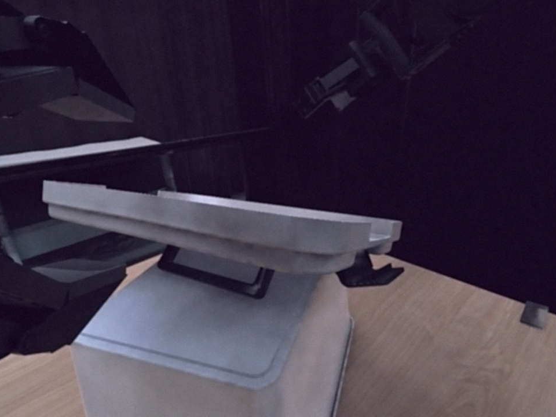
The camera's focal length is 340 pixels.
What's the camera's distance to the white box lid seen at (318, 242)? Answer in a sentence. From the viewpoint of this photo, the white box lid seen at (318, 242) is 14.8 centimetres away.
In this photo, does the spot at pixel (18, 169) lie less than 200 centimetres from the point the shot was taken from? yes
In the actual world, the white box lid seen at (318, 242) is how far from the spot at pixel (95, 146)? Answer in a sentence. The distance separating the white box lid seen at (318, 242) and the spot at pixel (95, 146) is roughly 201.8 centimetres.
